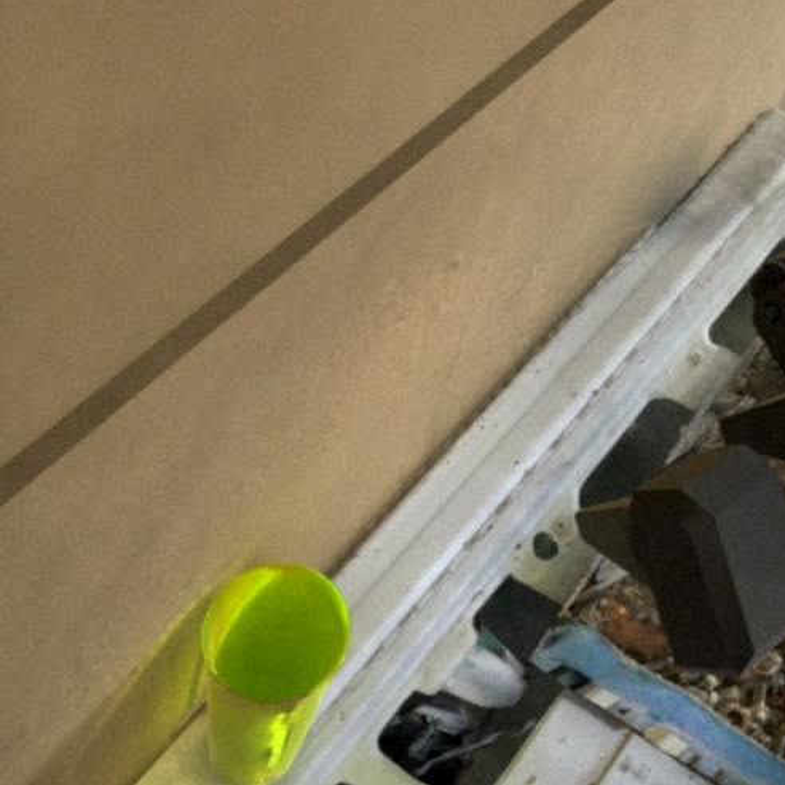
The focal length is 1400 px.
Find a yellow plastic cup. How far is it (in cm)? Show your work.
Position in the image: (292, 642)
Edge pixels: (201, 641), (320, 701)
Size in the image = √((320 − 201)² + (701 − 641)²) = 133 px
Real size ≈ 6.8 cm
Distance = focal length × real size ÷ size in the image = 1400 × 6.8 ÷ 133 = 71.6 cm
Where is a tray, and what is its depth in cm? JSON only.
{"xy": [758, 768], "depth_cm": 82.2}
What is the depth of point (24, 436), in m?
0.491
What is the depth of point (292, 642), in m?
0.767
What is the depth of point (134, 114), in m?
0.436
